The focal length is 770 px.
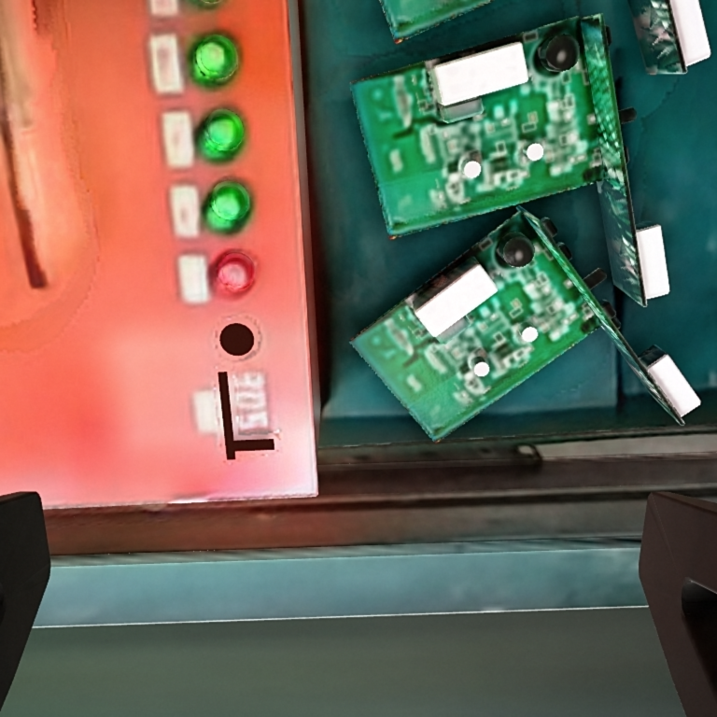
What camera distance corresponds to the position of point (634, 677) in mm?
326

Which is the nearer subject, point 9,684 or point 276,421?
point 9,684

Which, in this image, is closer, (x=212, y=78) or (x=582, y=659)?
(x=212, y=78)

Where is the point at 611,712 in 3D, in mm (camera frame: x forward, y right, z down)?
(333, 109, 153)

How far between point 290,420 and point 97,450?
0.064 meters

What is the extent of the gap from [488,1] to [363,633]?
9.62 inches

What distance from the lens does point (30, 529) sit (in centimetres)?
11.0

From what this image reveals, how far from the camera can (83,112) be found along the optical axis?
21.5 cm

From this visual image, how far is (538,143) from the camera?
28.1 centimetres

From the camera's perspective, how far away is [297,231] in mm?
228

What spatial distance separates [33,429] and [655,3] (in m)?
0.247

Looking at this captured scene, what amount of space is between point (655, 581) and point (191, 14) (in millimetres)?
180

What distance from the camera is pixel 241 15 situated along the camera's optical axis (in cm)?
20.8

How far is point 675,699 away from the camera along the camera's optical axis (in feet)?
1.085

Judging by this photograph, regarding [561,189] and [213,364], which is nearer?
[213,364]

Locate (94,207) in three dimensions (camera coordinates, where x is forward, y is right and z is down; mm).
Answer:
(224, -77, -44)

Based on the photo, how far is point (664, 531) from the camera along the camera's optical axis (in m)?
0.107

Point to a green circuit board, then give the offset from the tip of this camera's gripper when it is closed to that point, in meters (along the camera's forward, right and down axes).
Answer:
[529, 302], offset (0.186, 0.069, -0.048)
